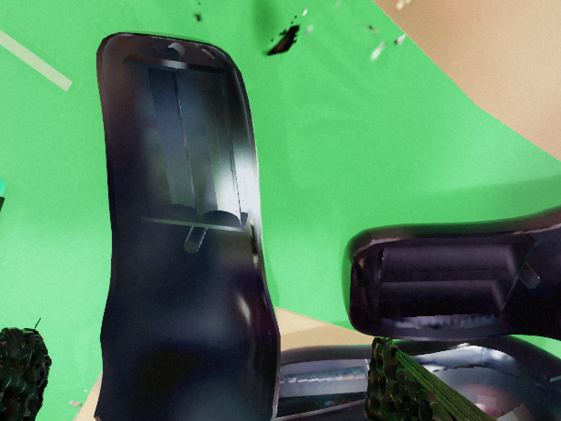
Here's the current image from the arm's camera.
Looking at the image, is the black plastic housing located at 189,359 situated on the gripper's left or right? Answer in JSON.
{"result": "left"}
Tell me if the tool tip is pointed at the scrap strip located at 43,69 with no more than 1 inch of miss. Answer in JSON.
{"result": false}
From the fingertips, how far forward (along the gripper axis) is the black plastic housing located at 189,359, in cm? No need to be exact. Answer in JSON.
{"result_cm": 5}
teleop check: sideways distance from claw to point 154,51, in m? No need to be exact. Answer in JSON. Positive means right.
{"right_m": -0.02}
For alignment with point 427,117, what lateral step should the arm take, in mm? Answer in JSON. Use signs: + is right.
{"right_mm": 72}
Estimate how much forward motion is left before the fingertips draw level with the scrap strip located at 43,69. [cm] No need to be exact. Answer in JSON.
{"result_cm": 6}
